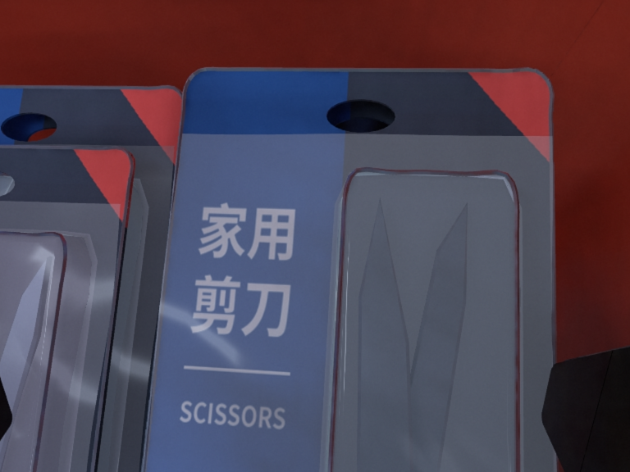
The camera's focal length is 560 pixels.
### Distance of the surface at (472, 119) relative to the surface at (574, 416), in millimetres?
Just about 83 millimetres.

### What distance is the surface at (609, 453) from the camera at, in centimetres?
6.9 centimetres from the camera.

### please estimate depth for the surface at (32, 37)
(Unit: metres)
It's 0.224 metres away.

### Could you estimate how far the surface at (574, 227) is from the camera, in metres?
Roughly 0.220 metres from the viewpoint.

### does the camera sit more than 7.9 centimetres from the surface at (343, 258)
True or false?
True

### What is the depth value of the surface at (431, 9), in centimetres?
19.0 centimetres or so.

